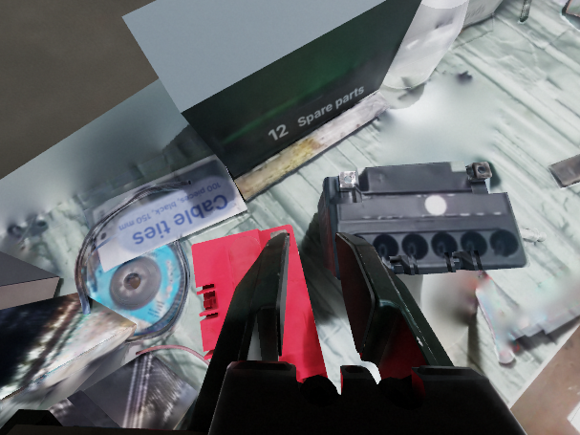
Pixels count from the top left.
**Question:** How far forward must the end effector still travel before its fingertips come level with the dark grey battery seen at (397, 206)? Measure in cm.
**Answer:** 2.4 cm.

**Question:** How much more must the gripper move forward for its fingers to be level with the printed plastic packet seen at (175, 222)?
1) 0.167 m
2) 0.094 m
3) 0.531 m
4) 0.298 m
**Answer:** 2) 0.094 m

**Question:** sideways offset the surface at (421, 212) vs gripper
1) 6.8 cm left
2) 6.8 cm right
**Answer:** 2) 6.8 cm right

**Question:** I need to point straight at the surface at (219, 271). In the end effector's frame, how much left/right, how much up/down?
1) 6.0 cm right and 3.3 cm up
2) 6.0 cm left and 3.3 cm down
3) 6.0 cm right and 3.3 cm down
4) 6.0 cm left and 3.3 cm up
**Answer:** 2) 6.0 cm left and 3.3 cm down

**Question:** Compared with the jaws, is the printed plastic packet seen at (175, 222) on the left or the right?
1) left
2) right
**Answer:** 1) left

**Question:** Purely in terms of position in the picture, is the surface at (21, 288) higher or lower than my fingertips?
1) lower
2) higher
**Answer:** 1) lower

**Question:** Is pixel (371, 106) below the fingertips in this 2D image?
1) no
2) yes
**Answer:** 1) no

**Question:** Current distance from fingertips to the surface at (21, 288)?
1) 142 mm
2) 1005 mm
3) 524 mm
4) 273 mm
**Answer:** 4) 273 mm

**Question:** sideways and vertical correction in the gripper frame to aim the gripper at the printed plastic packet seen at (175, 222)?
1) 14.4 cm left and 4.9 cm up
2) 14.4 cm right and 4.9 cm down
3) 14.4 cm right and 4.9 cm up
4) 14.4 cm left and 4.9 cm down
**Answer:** 4) 14.4 cm left and 4.9 cm down

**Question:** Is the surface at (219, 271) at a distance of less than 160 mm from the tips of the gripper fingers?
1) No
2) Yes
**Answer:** 2) Yes

